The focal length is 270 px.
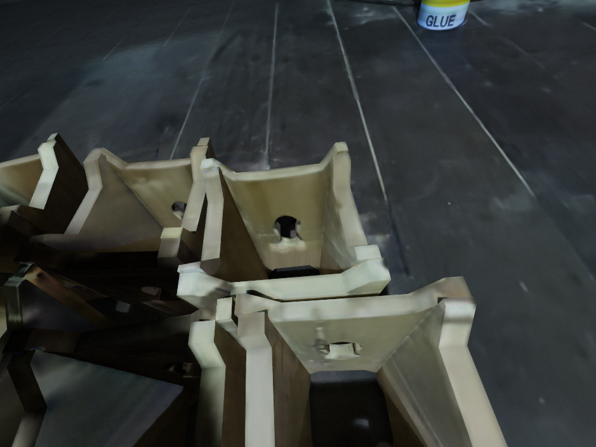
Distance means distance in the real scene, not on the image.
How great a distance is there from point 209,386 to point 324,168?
142 millimetres

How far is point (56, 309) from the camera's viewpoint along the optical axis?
16.5cm

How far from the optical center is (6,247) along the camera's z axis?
0.189 m

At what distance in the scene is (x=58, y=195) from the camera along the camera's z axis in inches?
8.75

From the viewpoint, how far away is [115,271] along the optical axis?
0.537ft

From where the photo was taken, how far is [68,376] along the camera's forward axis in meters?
0.131

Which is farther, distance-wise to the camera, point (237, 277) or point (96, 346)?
point (237, 277)

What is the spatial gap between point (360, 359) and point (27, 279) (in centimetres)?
21.0

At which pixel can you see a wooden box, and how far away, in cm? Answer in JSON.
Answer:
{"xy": [457, 434], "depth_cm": 10.7}

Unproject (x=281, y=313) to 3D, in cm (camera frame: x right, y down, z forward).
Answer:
(-0.8, 4.4, 13.0)

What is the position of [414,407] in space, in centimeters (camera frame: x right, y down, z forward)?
(6.4, 10.2, 15.1)

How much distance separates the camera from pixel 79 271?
0.163 metres

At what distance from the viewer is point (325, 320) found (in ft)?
0.421

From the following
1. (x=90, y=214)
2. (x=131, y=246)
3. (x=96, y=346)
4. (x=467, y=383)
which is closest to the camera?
(x=467, y=383)

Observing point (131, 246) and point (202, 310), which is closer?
point (202, 310)

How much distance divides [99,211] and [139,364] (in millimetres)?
115

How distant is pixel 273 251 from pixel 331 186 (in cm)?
10.2

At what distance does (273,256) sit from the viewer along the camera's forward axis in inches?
10.68
